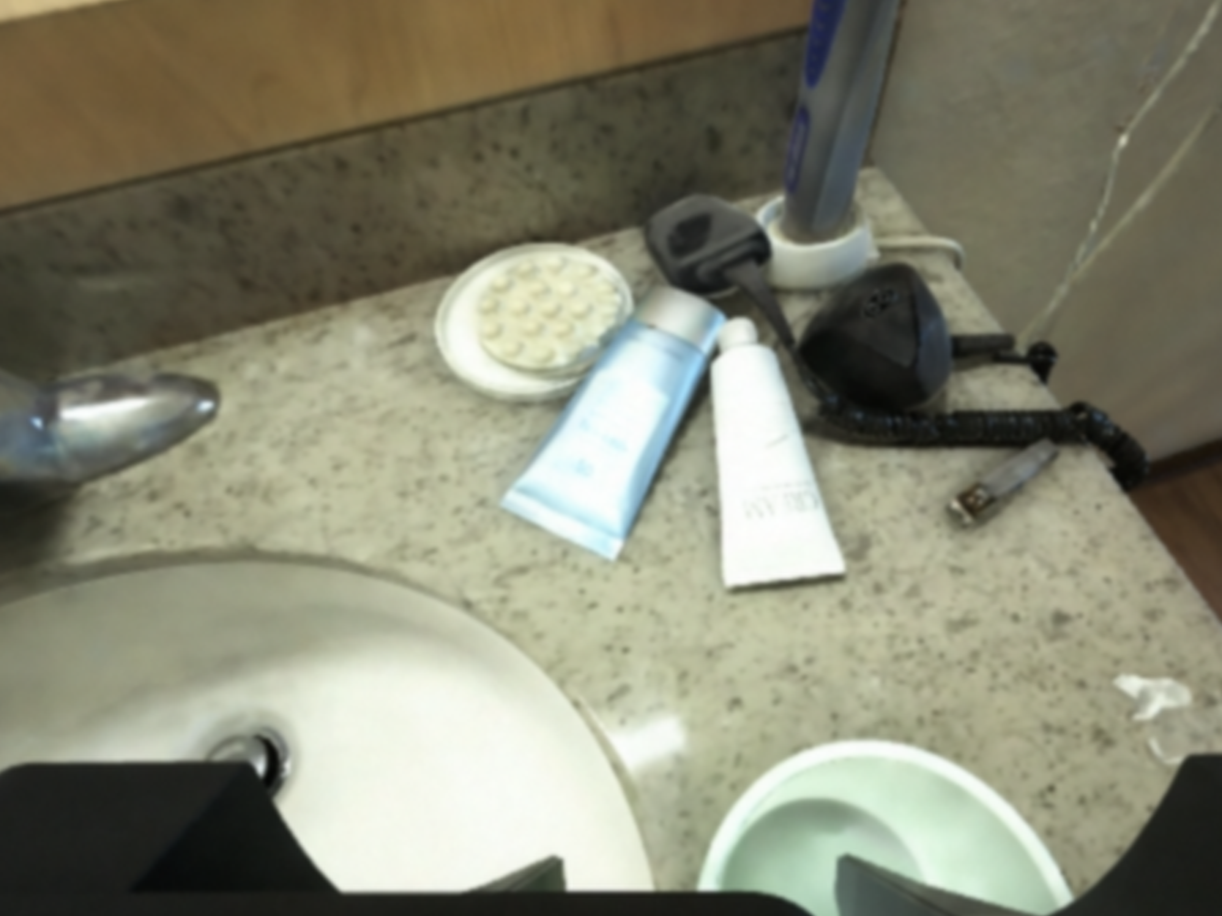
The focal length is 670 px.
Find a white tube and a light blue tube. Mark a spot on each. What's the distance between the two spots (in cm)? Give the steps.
White tube: at (758, 482), depth ≈ 25.5 cm
Light blue tube: at (580, 466), depth ≈ 27.1 cm
Difference in the image plane ≈ 7.0 cm
Depth difference = 27.1 − 25.5 = 1.6 cm
Total distance = √(difference in the image plane² + depth difference²) = √(7.0² + 1.6²) = 7.2 cm
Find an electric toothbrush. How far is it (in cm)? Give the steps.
Location: (843, 58)
Edges: (809, 29), (887, 46)
Apparent size = √((887 − 809)² + (46 − 29)²) = 80 px
Actual size ≈ 2.9 cm
Distance from the camera = focal length × actual size ÷ apparent size = 670 × 2.9 ÷ 80 = 24.3 cm
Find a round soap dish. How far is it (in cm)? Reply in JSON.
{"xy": [468, 362], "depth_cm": 29.9}
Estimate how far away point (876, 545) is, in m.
0.262
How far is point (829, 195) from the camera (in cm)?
28.8
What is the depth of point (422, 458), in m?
0.287
